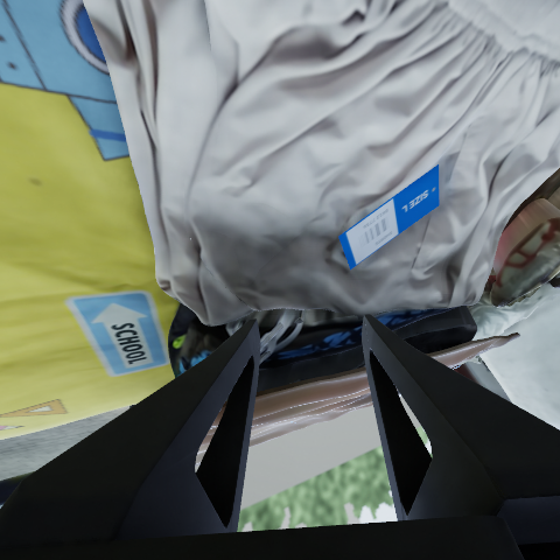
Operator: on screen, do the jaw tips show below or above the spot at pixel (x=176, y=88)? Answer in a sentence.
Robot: In the image, the jaw tips are below the spot at pixel (x=176, y=88).
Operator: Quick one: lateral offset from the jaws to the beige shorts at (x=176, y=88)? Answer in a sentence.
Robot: The lateral move that lines the hand up with the beige shorts at (x=176, y=88) is 5.7 cm left.
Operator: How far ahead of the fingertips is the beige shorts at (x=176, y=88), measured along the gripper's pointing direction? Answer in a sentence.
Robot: In the gripper's forward direction, the gap from the tips to the beige shorts at (x=176, y=88) measures 6.3 cm.
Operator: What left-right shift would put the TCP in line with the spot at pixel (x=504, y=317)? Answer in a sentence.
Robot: The lateral shift required before the jaws line up with the spot at pixel (x=504, y=317) is 30.4 cm right.
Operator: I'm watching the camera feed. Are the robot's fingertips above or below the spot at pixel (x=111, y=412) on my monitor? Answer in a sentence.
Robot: The robot's fingertips appear above the spot at pixel (x=111, y=412) in the photo.
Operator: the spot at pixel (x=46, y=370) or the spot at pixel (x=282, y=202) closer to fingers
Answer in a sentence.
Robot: Measured against the spot at pixel (x=46, y=370) and the spot at pixel (x=282, y=202), the gripper tips sit closer to the spot at pixel (x=282, y=202).
